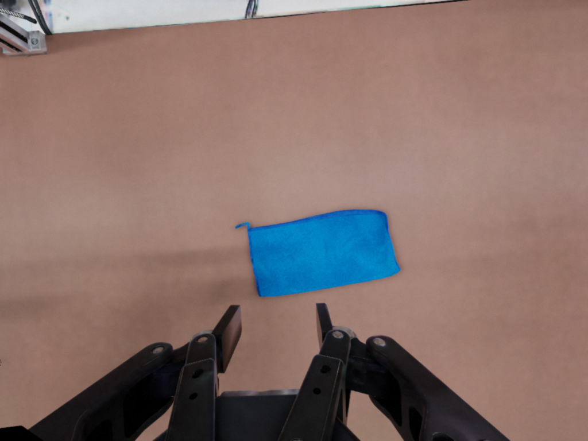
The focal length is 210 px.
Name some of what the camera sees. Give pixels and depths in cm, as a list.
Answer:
- blue towel (296, 243): 43.8 cm

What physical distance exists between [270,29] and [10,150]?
603 millimetres

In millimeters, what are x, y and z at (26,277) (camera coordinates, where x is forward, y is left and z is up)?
(451, 576, -123)

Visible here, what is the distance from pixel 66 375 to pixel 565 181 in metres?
1.133

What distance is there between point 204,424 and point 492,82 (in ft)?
2.163

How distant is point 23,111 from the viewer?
0.441m

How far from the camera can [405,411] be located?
0.076m

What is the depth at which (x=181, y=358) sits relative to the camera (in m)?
0.098

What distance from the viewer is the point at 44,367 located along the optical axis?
0.457m

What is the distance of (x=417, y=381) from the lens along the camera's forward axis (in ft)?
0.241

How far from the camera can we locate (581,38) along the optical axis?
1.385 ft

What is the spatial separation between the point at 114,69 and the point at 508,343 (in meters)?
1.005

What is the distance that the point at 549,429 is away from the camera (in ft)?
1.465

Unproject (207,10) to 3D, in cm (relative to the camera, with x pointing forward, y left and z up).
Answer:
(44.1, 18.3, 44.3)

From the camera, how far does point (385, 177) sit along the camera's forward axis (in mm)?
435
